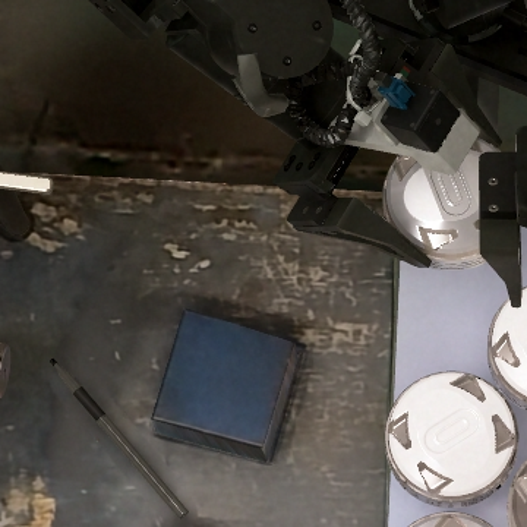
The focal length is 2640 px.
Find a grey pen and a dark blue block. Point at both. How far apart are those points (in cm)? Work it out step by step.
Grey pen: pixel (88, 404), depth ~ 165.9 cm
Dark blue block: pixel (214, 372), depth ~ 163.2 cm
Difference in the image plane ~ 8.4 cm
Depth difference = 165.9 - 163.2 = 2.7 cm
Total distance = sqrt(difference in the image plane**2 + depth difference**2) = sqrt(8.4**2 + 2.7**2) = 8.8 cm
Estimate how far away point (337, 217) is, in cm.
152.9
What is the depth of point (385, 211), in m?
1.588
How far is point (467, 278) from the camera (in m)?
1.689
